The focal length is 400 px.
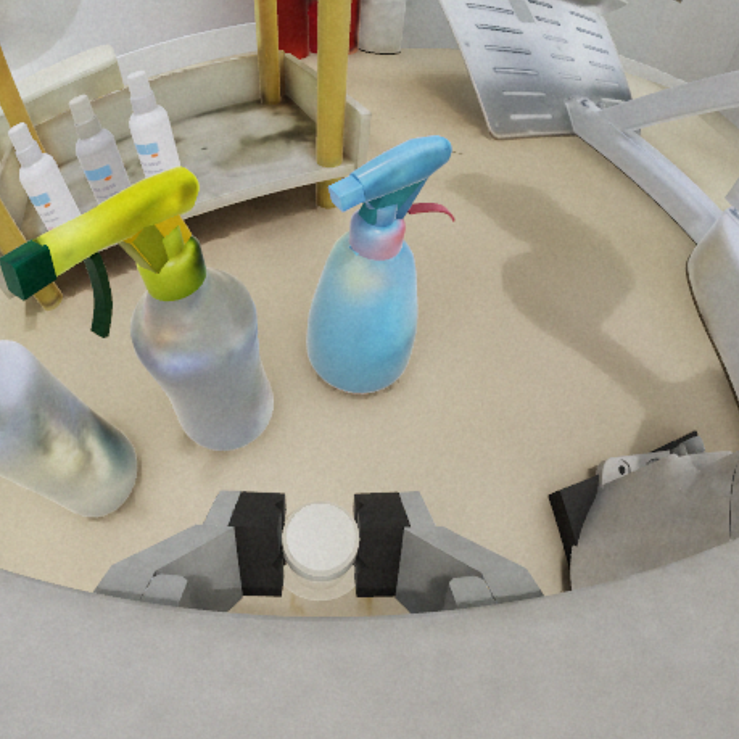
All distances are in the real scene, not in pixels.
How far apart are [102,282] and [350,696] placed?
155 mm

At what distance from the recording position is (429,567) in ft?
0.214

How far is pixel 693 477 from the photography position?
19.3 cm

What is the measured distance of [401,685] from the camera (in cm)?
2.8

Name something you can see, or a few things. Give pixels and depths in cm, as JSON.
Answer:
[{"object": "small grey spray bottle", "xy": [97, 156], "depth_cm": 25.8}, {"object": "blue spray bottle", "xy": [345, 355], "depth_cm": 27.6}, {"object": "translucent spray bottle", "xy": [15, 421], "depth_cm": 13.9}]

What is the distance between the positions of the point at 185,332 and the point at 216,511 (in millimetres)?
134

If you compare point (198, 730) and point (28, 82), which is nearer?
point (198, 730)

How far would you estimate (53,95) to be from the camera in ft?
1.349

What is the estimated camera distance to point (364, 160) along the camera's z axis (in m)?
0.390

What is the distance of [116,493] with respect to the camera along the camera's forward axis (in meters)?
0.239

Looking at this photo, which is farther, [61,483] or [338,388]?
[338,388]

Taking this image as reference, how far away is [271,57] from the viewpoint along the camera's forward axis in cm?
40.3

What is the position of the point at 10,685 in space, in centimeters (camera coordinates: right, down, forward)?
(-3.2, 2.9, 1.8)

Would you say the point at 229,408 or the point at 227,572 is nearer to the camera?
the point at 227,572

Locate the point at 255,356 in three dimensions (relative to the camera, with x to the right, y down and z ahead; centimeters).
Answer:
(-6.7, -0.8, 23.0)

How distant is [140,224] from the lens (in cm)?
13.1

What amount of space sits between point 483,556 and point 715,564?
0.128ft

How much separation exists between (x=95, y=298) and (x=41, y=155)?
0.832 feet
